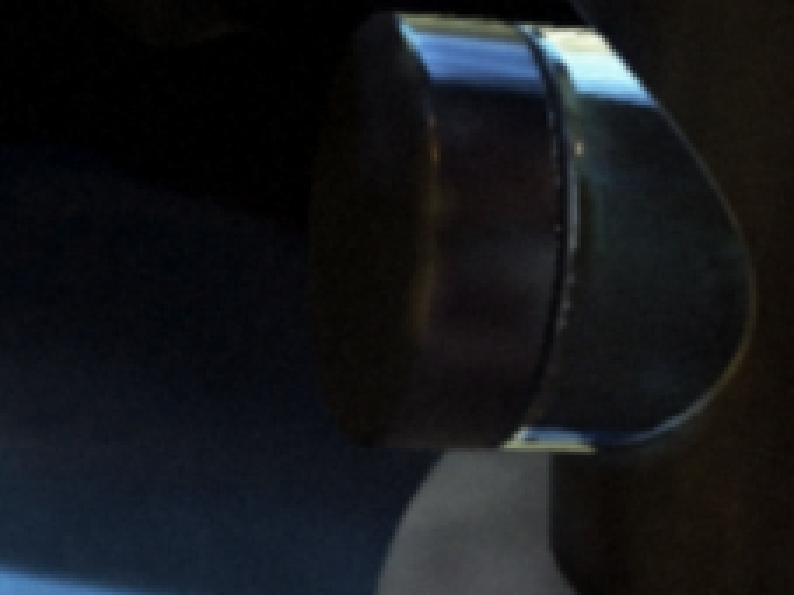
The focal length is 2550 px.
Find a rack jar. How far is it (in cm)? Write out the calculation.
Pixel: (508, 232)
Edges: (528, 24), (528, 448)
Apparent span = 448 - 24 = 424 px
Real span ~ 4.2 cm
Distance = focal length * real span / apparent span = 2550 * 4.2 / 424 = 25.3 cm
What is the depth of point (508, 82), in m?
0.242
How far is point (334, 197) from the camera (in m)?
0.265
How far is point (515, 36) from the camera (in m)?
0.249
